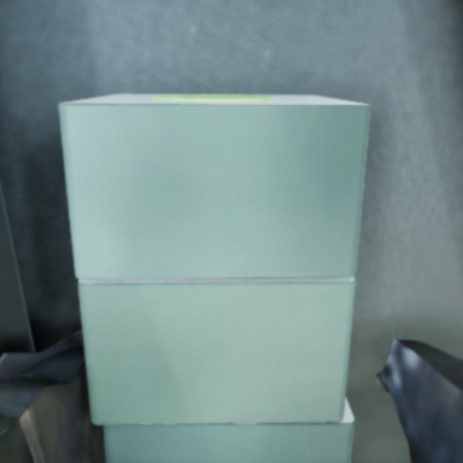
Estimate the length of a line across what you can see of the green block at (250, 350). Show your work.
True size ≈ 3.6 cm
Endpoints: (84, 352), (349, 350)
Size in the image = √((349 − 84)² + (352 − 350)²) = 265 px
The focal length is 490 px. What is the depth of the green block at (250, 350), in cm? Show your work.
Depth = focal length × true size ÷ size in the image = 490 × 3.6 ÷ 265 = 6.7 cm
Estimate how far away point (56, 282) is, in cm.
10.2
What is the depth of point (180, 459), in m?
0.070
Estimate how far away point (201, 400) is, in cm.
6.7
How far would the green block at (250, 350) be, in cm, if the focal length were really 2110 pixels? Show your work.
Depth = focal length × true size ÷ size in the image = 2110 × 3.6 ÷ 265 = 28.7 cm
